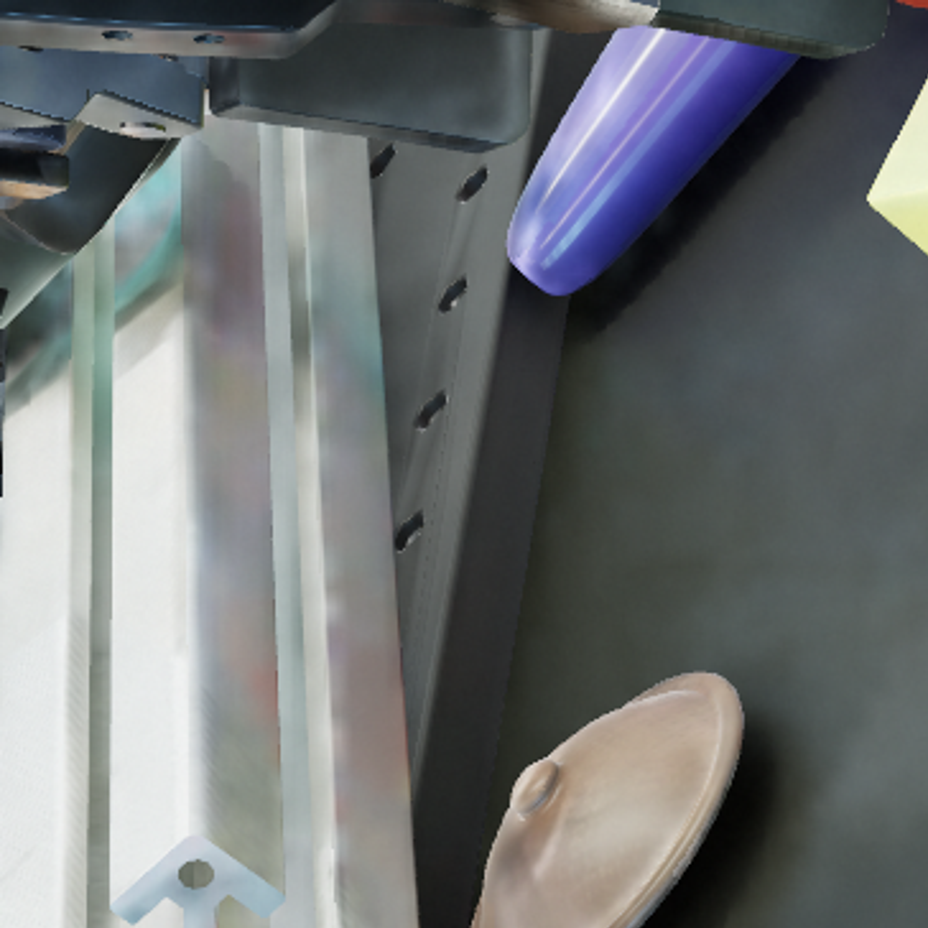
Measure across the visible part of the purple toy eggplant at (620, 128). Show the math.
Physical span ≈ 2.1 cm
Opposite edges: (578, 90), (685, 185)
Apparent span = √((685 - 578)² + (185 - 90)²) = 143 px
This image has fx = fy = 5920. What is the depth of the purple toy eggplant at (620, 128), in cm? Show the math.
Distance from the camera = focal length · physical span / apparent span = 5920 · 2.1 / 143 = 86.9 cm
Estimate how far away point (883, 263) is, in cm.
80.0
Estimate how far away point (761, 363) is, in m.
0.810
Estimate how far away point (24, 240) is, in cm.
83.3
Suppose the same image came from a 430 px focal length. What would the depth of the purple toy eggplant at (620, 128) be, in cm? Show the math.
Distance from the camera = focal length · physical span / apparent span = 430 · 2.1 / 143 = 6.3 cm
